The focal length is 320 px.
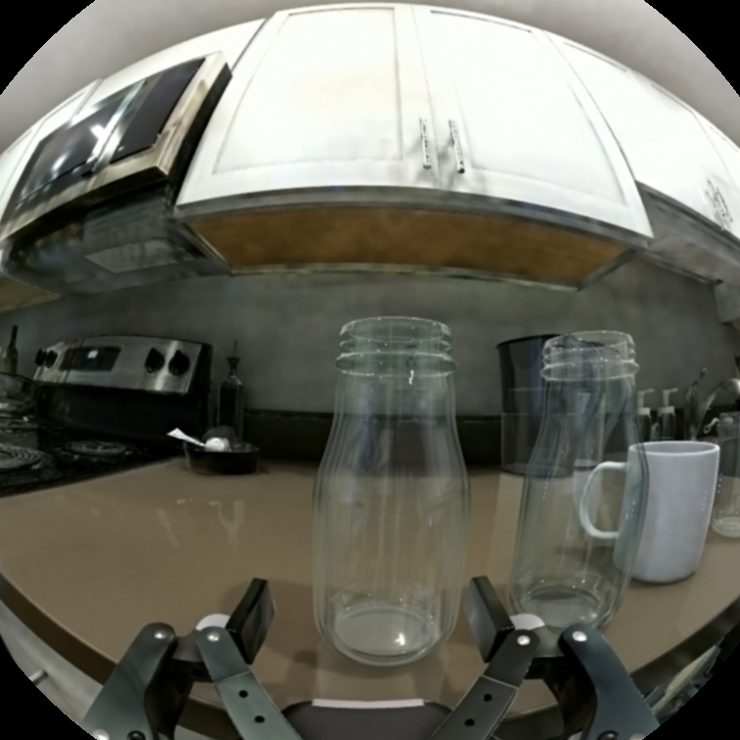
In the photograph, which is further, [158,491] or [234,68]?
[234,68]

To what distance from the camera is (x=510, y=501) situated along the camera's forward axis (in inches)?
14.81

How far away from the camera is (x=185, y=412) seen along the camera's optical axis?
0.641 meters

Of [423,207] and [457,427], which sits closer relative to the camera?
[423,207]

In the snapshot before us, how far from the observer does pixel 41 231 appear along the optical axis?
0.420 m

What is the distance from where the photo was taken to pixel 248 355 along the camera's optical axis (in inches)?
28.59

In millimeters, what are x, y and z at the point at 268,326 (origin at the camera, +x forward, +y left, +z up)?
(733, 245, 104)

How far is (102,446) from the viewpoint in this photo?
0.480 meters

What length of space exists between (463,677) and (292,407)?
658mm

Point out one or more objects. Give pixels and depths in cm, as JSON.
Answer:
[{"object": "bottle", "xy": [236, 411], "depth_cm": 65.0}, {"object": "black dish", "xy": [242, 465], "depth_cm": 48.7}, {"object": "clear glass container", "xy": [410, 496], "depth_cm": 10.9}]

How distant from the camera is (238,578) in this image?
0.590 feet

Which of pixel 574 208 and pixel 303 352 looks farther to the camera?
pixel 303 352

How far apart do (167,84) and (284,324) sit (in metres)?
0.670

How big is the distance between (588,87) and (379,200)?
769mm

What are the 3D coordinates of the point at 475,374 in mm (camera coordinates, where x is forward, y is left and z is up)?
(711, -246, -11)

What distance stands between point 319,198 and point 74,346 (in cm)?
85.3

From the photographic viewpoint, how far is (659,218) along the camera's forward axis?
47.2cm

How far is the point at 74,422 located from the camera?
24.98 inches
